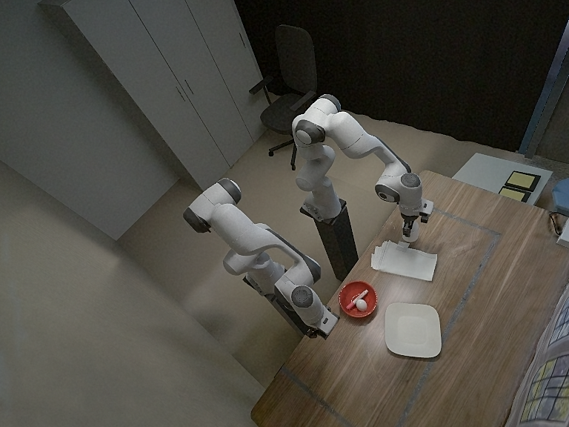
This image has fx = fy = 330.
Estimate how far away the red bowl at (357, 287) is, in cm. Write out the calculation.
Physical span ≈ 16.6 cm
Edge pixels: (338, 299), (377, 299)
Span in the image = 377 − 338 = 39 px
Distance from the camera = focal length × physical span ÷ span in the image = 330 × 16.6 ÷ 39 = 140.5 cm
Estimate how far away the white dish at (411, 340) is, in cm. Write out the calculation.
Physical span ≈ 21.1 cm
Edge pixels: (385, 330), (439, 330)
Span in the image = 439 − 385 = 54 px
Distance from the camera = focal length × physical span ÷ span in the image = 330 × 21.1 ÷ 54 = 128.9 cm
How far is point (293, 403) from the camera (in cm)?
132.7
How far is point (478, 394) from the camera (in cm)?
117.5
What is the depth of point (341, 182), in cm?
303.7
